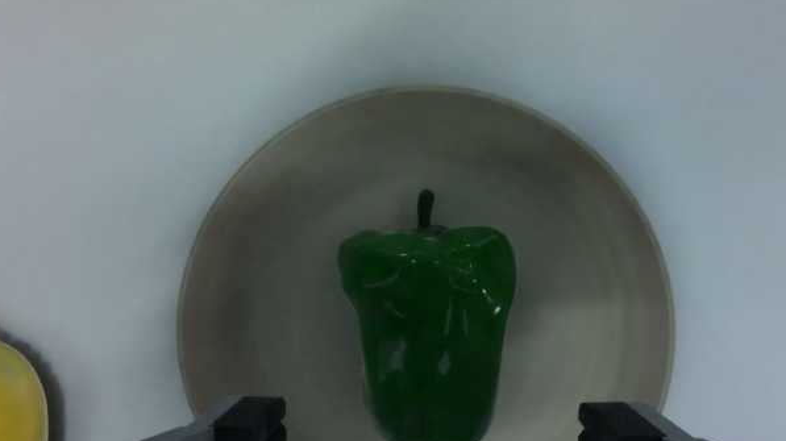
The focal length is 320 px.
Distance from the end of the fingers to the green pepper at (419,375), please. Give it in cm.
2.9 cm
the 3d offset from hand to the spot at (500,241) in hand frame
Give it in cm.
2.4 cm right, then 4.9 cm up, then 2.1 cm forward
What direction, left or right, puts the gripper in line with the spot at (482,17)?
right
teleop check: sideways distance from claw to the spot at (30,165)? Give it in cm.
22.0 cm left
Depth reading at the spot at (30,165)? Give it in cm.
17.9 cm
